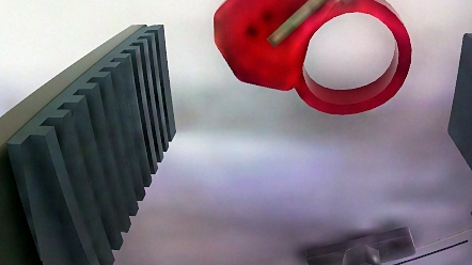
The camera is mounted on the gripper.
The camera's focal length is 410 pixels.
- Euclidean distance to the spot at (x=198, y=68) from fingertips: 3.4 centimetres
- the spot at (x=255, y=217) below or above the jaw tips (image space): below
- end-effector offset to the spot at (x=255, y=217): 1.5 centimetres left; 5.8 centimetres down; 2.6 centimetres forward
